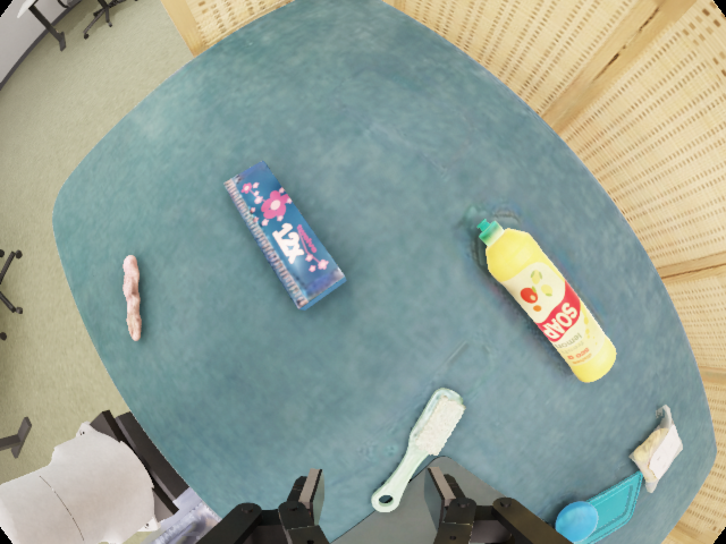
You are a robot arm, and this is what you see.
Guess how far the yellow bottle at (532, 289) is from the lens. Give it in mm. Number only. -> 269
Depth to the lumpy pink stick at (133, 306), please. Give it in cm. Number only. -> 29.5
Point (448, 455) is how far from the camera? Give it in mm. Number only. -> 293
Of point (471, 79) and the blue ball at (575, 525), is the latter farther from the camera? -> No.
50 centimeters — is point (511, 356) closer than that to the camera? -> Yes.
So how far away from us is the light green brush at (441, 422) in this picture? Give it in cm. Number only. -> 27.9
